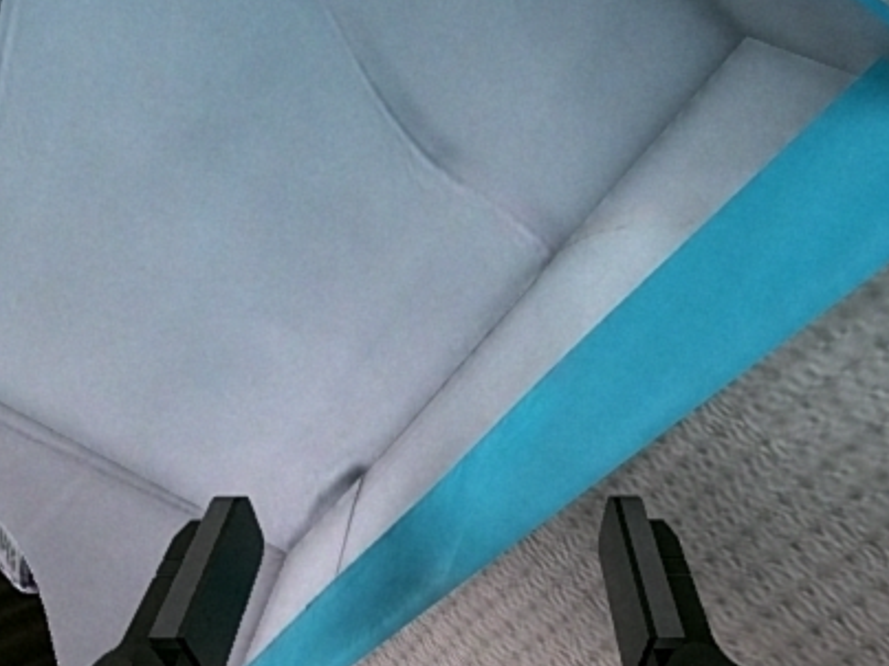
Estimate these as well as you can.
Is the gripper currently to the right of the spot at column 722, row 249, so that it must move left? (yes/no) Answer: No.
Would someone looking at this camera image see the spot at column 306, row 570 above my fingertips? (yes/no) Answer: No.
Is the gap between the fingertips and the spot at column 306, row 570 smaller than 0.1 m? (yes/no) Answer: No.
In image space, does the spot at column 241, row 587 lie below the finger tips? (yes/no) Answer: Yes.
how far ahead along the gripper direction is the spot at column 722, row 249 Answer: Around 0.009 m.
